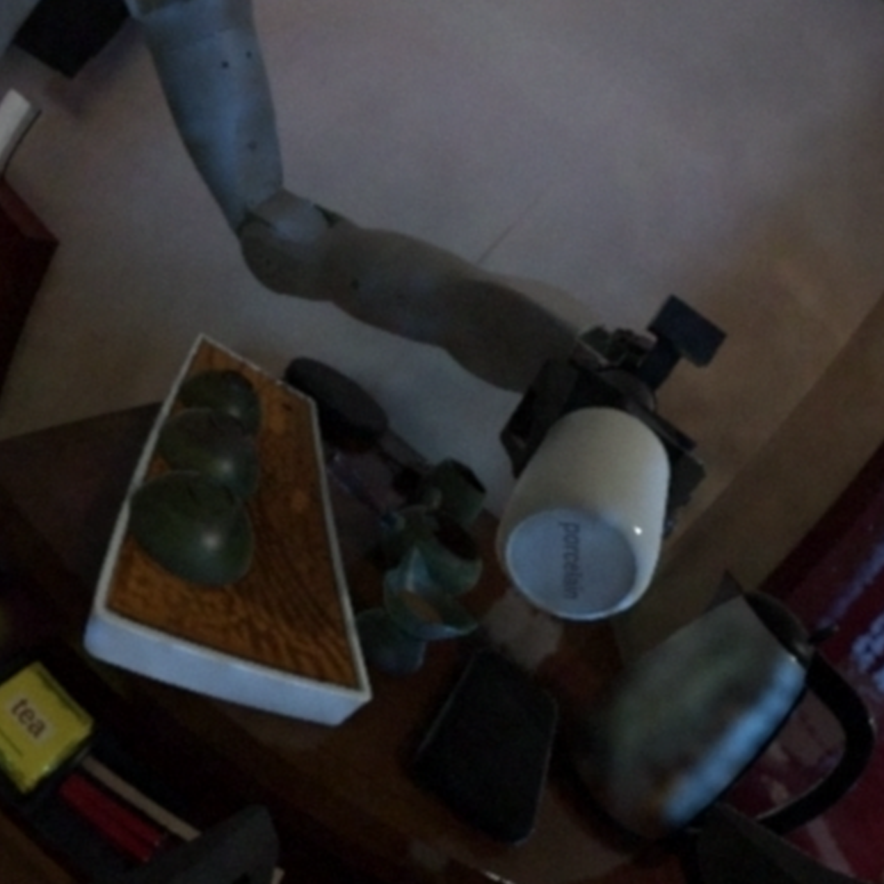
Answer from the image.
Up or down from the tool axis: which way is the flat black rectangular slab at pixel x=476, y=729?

down

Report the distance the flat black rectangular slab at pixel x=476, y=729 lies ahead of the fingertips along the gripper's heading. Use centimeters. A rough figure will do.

21

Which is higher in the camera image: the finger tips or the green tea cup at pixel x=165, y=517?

the green tea cup at pixel x=165, y=517

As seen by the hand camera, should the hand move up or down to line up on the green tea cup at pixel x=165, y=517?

up

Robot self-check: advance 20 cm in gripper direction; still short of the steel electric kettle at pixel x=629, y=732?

yes

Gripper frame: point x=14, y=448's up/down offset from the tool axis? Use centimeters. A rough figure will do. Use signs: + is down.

-6

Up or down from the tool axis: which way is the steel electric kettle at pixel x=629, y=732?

down

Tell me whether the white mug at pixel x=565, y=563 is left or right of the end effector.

right

